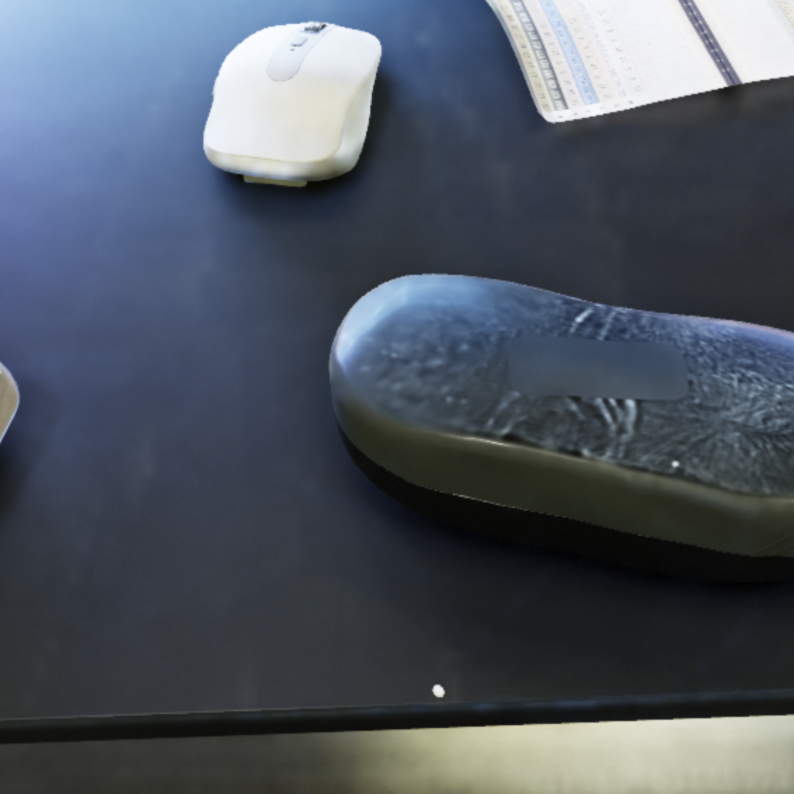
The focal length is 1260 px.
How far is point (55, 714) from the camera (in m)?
0.356
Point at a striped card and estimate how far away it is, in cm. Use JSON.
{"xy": [720, 3], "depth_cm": 54.1}
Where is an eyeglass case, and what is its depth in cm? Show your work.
Pixel: (731, 421)
Edges: (590, 556), (633, 310)
Apparent span = √((633 - 590)² + (556 - 310)²) = 250 px
Physical span ≈ 7.4 cm
Depth = focal length · physical span / apparent span = 1260 · 7.4 / 250 = 37.3 cm
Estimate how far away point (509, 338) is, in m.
0.373
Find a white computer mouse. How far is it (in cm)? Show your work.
Pixel: (288, 86)
Edges: (213, 89), (368, 117)
Apparent span = √((368 - 213)² + (117 - 89)²) = 158 px
Physical span ≈ 6.2 cm
Depth = focal length · physical span / apparent span = 1260 · 6.2 / 158 = 49.4 cm
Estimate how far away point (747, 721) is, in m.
1.060
